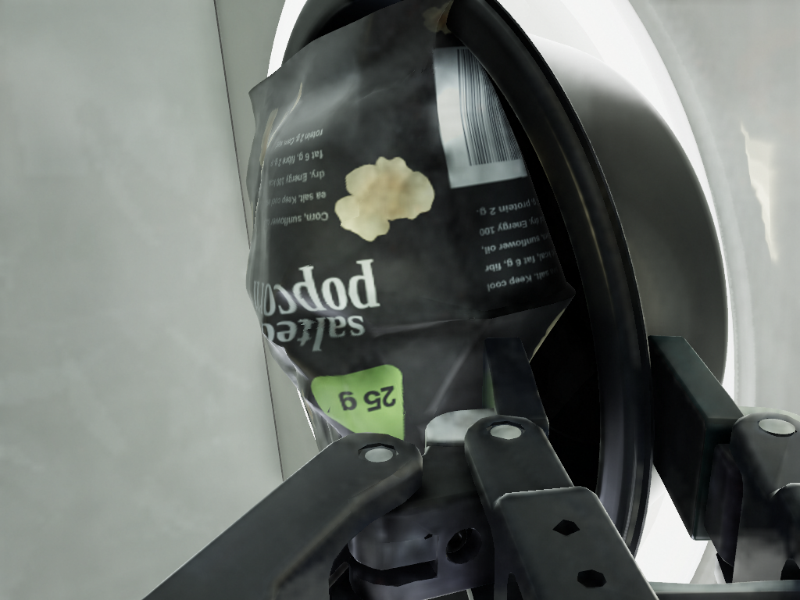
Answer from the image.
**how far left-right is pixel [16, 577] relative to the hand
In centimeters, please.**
Roughly 22.9 centimeters left.

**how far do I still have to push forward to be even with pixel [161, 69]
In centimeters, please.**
Looks like 29.0 centimeters.

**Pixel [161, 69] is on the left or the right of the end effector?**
Should be left.

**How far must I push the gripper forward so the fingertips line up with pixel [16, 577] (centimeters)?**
Looks like 20.0 centimeters.

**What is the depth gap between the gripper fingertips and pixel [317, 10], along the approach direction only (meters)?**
Approx. 0.082 meters.

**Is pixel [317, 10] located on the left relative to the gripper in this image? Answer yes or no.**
yes

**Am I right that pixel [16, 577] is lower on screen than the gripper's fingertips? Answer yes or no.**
Yes.

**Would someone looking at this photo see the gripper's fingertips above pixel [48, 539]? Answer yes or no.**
Yes.

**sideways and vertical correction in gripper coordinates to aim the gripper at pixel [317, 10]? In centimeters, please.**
Go 5.9 centimeters left and 7.0 centimeters up.

